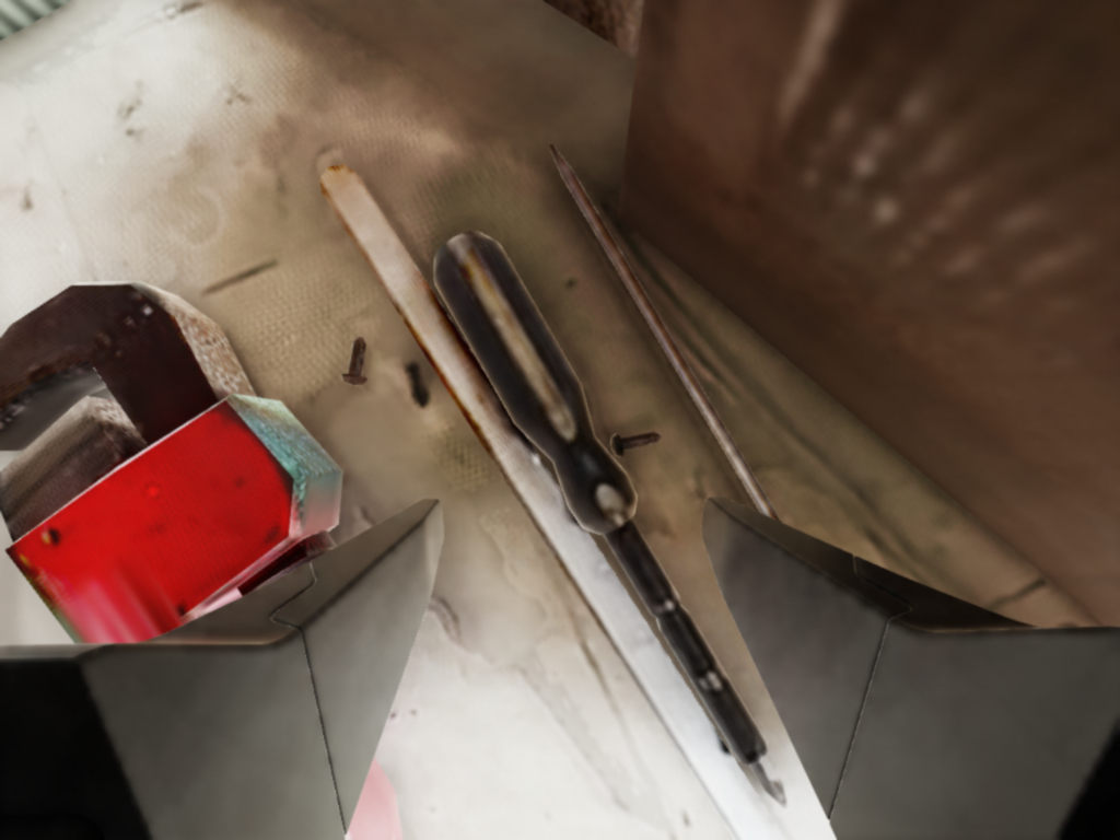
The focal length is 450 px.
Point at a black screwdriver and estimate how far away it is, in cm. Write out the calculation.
Location: (499, 331)
Edges: (452, 237), (774, 800)
Span in pixels = sqrt((774 - 452)^2 + (800 - 237)^2) = 649 px
Real span ≈ 17.4 cm
Distance = focal length * real span / span in pixels = 450 * 17.4 / 649 = 12.1 cm
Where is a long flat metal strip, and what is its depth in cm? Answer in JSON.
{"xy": [640, 665], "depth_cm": 13.0}
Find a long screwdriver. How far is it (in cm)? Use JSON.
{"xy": [599, 225], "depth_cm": 13.0}
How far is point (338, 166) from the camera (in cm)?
14.2
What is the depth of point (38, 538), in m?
0.109
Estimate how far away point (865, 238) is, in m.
0.088
